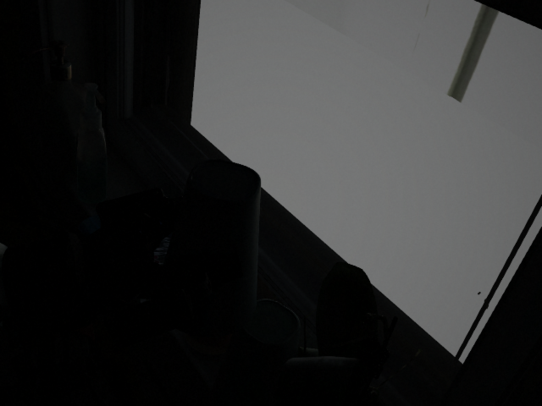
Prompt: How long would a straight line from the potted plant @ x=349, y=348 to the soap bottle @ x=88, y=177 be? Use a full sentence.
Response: The estimated distance from the soap bottle @ x=88, y=177 to the potted plant @ x=349, y=348 is 47.0 cm.

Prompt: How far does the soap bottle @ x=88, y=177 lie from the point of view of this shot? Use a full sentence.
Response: The range from the camera to the soap bottle @ x=88, y=177 is 79.0 cm.

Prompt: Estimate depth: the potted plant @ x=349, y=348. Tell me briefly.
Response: The depth of the potted plant @ x=349, y=348 is 49.0 cm.

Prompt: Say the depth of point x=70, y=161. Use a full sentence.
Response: From the viewpoint of this photo, point x=70, y=161 is 83.9 cm away.

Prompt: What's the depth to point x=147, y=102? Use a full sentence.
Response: The distance from the camera to point x=147, y=102 comes out to 96.2 cm.

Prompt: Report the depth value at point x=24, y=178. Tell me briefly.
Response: The camera is separated from point x=24, y=178 by 115.2 cm.

